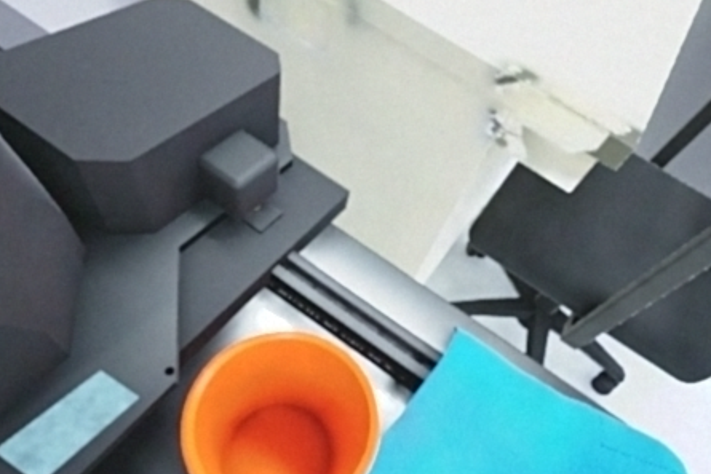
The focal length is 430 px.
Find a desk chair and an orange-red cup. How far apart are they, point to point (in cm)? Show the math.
Desk chair: at (663, 278), depth ≈ 54.4 cm
Orange-red cup: at (269, 412), depth ≈ 20.1 cm
Difference in the image plane ≈ 42.2 cm
Depth difference = 54.4 - 20.1 = 34.3 cm
Total distance = sqrt(difference in the image plane^2 + depth difference^2) = sqrt(42.2^2 + 34.3^2) = 54.4 cm
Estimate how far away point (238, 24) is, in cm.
59.8
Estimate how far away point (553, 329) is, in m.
1.05
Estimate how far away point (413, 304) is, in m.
0.26
